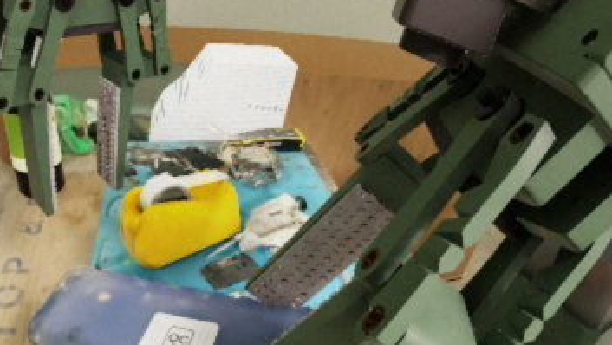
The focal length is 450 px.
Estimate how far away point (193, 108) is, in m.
0.571
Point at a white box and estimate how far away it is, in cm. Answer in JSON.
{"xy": [226, 99], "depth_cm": 58.0}
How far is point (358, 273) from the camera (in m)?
0.101
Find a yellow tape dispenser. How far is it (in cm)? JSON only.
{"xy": [179, 222], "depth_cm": 35.7}
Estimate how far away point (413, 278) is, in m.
0.082
